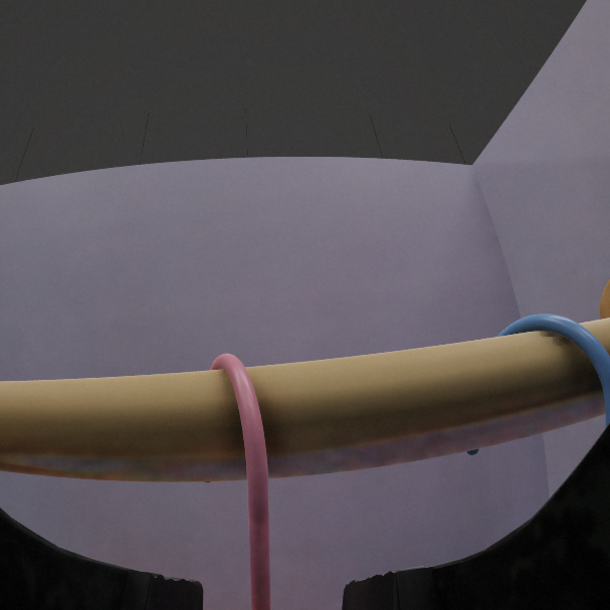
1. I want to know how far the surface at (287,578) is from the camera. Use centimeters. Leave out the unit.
34.3
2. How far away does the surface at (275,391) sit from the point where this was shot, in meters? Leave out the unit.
0.092
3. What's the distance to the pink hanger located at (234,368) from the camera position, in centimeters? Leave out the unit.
9.2
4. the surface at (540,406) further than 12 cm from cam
no
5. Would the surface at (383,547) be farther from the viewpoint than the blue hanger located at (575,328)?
yes
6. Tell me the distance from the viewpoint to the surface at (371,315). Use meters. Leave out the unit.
0.455
